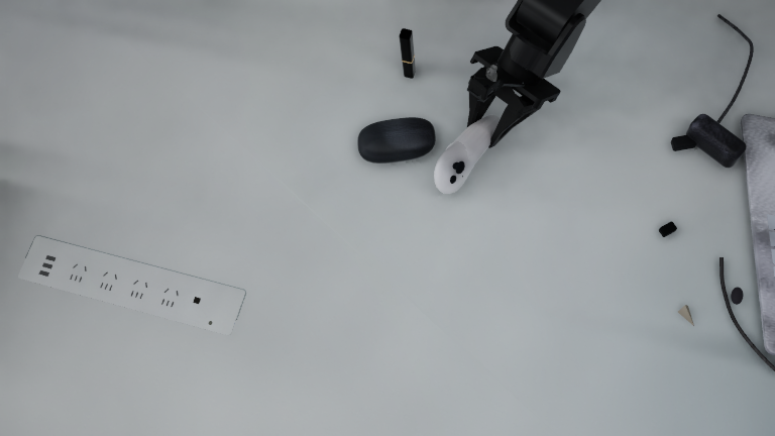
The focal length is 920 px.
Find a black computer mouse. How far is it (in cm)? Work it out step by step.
Pixel: (415, 131)
Opposite edges: (357, 146), (435, 134)
Size in pixels = sqrt((435 - 357)^2 + (146 - 134)^2) = 79 px
Physical size ≈ 10.3 cm
Distance = focal length * physical size / size in pixels = 920 * 10.3 / 79 = 119.9 cm
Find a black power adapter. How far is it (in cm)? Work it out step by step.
Pixel: (730, 148)
Opposite edges: (687, 130), (734, 164)
Size in pixels = sqrt((734 - 687)^2 + (164 - 130)^2) = 58 px
Physical size ≈ 7.1 cm
Distance = focal length * physical size / size in pixels = 920 * 7.1 / 58 = 112.6 cm
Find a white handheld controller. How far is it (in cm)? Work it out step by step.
Pixel: (467, 151)
Opposite edges: (452, 142), (478, 160)
Size in pixels = sqrt((478 - 452)^2 + (160 - 142)^2) = 32 px
Physical size ≈ 3.9 cm
Distance = focal length * physical size / size in pixels = 920 * 3.9 / 32 = 112.1 cm
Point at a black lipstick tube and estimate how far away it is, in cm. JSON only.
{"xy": [408, 43], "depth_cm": 116.3}
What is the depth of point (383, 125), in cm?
119.6
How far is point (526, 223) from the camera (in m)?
1.16
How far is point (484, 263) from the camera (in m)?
1.14
